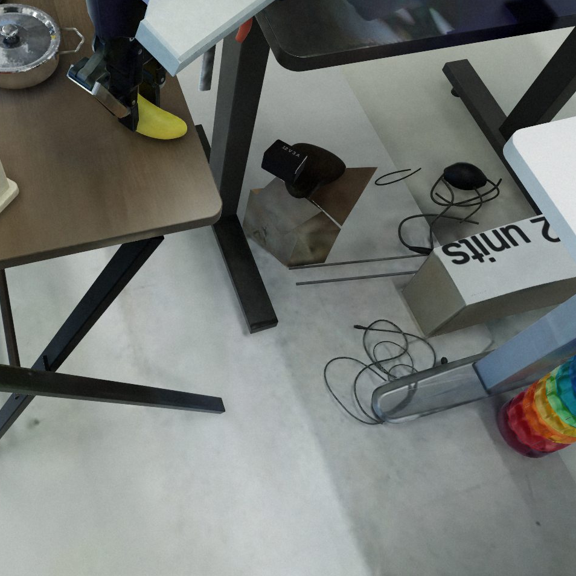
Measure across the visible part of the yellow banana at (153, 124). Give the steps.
Physical size ≈ 3.0 cm
Edges: (147, 136), (163, 110)
Size in pixels = √((163 − 147)² + (136 − 110)²) = 31 px
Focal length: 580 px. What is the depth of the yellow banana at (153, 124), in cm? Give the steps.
Distance from the camera = focal length × physical size ÷ size in pixels = 580 × 3.0 ÷ 31 = 56.1 cm
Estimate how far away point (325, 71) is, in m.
1.640
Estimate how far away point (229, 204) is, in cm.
126.1
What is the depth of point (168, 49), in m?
0.383
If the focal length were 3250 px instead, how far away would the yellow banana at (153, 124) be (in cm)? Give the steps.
Distance from the camera = focal length × physical size ÷ size in pixels = 3250 × 3.0 ÷ 31 = 314.5 cm
